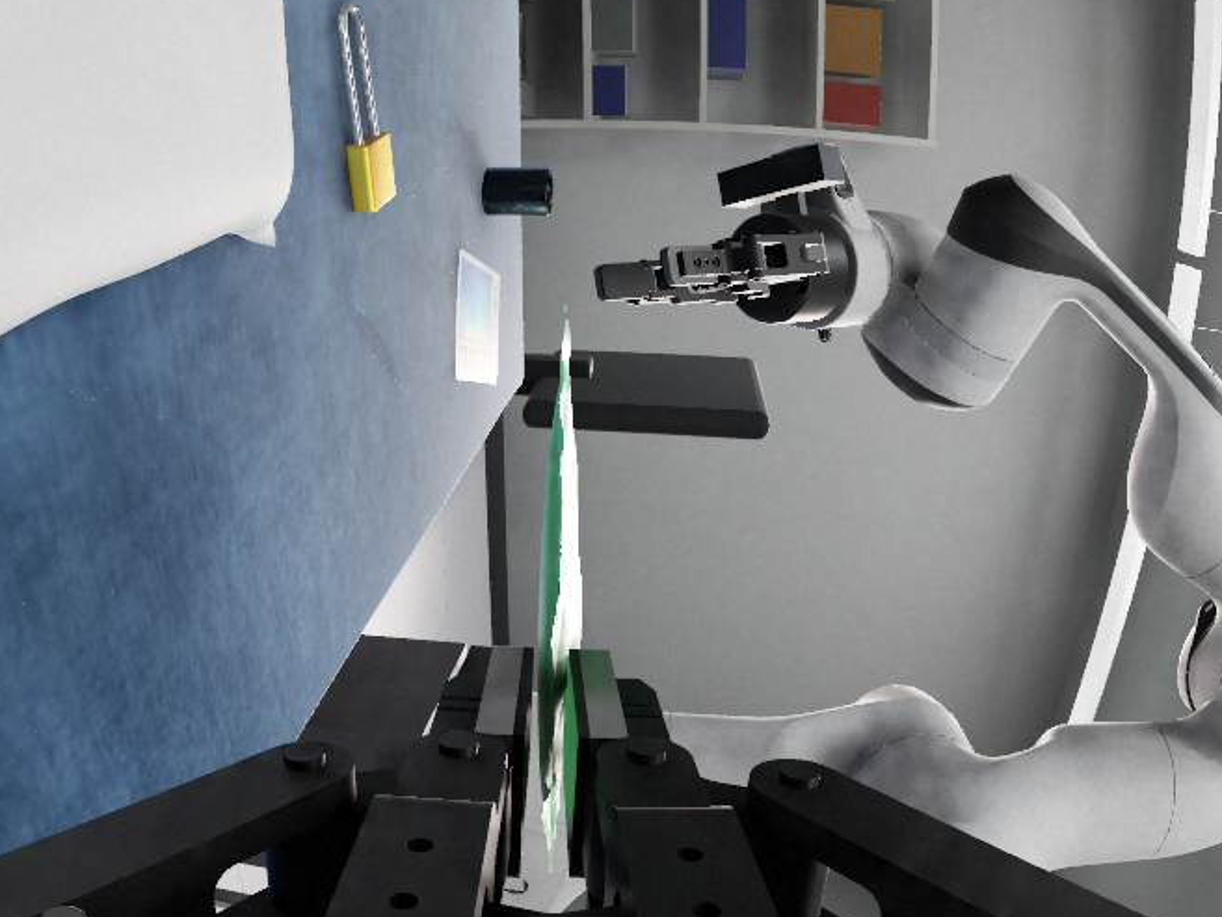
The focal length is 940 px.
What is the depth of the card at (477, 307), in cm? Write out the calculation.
True size ≈ 9.1 cm
Endpoints: (475, 381), (479, 260)
Size in pixels = √((479 - 475)² + (381 - 260)²) = 121 px
Depth = focal length · true size / size in pixels = 940 · 9.1 / 121 = 70.7 cm
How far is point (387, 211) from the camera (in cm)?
46.9
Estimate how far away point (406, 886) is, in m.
0.076
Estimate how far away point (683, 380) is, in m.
1.692
